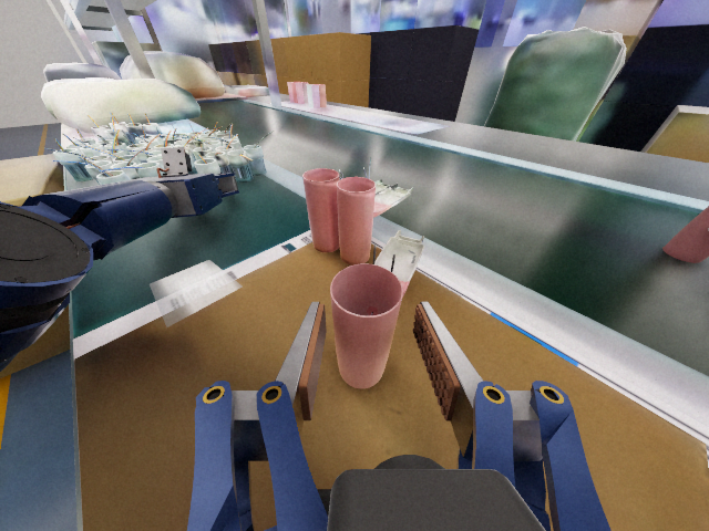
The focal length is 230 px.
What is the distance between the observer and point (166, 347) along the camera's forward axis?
19.2 cm

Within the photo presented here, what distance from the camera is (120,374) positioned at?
0.576 ft

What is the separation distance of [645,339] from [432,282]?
196 mm

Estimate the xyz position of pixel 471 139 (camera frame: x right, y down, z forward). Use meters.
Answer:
(0.378, -0.406, 0.733)

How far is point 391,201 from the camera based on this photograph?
29.7 centimetres

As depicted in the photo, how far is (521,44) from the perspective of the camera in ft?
3.76

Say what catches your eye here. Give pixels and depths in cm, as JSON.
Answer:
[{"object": "flat cardboard carton", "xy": [492, 310], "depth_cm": 22.6}]

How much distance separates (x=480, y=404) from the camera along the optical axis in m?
0.07

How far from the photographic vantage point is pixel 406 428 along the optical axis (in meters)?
0.15

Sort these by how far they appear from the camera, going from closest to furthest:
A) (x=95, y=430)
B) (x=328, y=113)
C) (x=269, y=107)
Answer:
(x=95, y=430) → (x=328, y=113) → (x=269, y=107)

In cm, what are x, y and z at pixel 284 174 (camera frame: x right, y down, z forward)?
(-15.3, -19.9, 49.4)

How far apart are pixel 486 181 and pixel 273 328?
0.52m

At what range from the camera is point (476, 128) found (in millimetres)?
858

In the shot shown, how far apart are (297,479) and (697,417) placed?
0.28 metres

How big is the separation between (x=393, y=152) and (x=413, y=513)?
725mm

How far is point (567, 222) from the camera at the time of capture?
36.7 centimetres

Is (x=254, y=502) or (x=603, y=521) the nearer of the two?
(x=603, y=521)

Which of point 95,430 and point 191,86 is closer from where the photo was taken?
point 95,430
